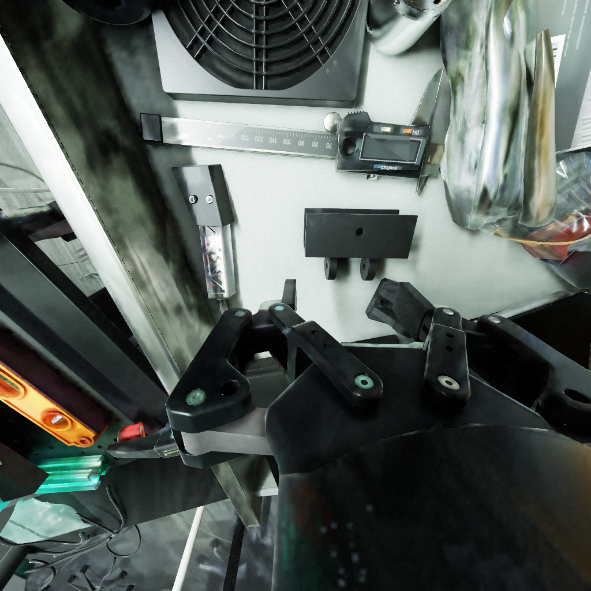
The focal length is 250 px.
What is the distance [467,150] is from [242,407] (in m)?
0.201

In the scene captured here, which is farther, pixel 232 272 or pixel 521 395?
pixel 232 272

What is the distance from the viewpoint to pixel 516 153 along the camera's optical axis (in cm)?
14.9

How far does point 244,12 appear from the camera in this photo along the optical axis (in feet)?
0.461

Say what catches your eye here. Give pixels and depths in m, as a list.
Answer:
- black bracket (354, 235): 0.172 m
- spirit level (56, 397): 0.222 m
- digital caliper (356, 149): 0.167 m

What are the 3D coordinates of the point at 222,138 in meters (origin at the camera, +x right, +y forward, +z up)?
(-0.051, 0.173, 0.110)

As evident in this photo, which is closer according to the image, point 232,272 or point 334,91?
point 334,91

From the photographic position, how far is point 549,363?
88 mm

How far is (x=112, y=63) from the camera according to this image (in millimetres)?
160

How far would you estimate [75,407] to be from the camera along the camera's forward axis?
232 mm

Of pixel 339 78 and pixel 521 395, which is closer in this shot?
pixel 521 395

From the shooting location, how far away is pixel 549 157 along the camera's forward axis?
0.454 ft

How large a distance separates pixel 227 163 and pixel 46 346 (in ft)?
0.742

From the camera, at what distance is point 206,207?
184 millimetres

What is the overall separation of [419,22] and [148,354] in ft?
0.816

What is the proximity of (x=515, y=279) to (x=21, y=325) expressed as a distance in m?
0.434

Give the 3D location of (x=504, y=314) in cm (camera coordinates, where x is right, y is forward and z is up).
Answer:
(18.1, 21.3, -1.7)

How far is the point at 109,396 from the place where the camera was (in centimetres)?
25.0
